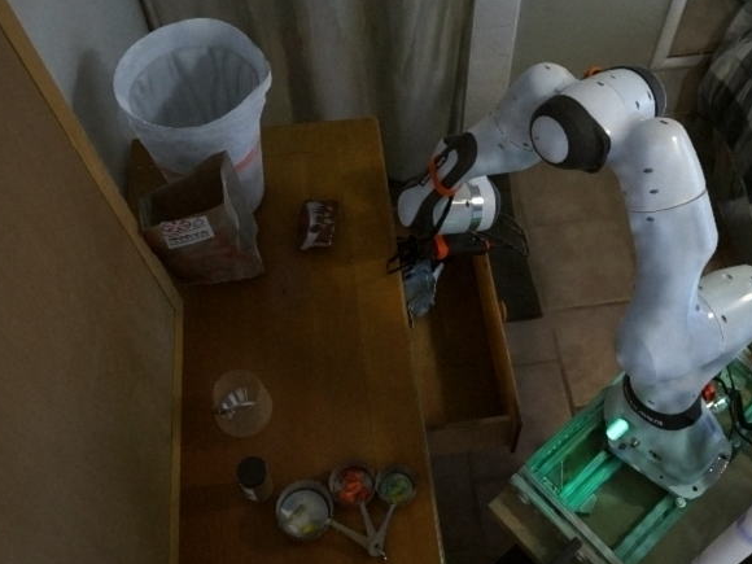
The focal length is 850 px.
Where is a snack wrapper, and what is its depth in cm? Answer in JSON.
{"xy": [314, 217], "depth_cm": 157.9}
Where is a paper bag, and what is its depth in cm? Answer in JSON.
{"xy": [186, 224], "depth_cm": 130.7}
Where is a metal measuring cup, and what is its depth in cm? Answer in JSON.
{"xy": [311, 489], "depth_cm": 132.1}
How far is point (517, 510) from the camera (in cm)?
142.5
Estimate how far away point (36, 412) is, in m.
0.869
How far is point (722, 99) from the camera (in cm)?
238.4
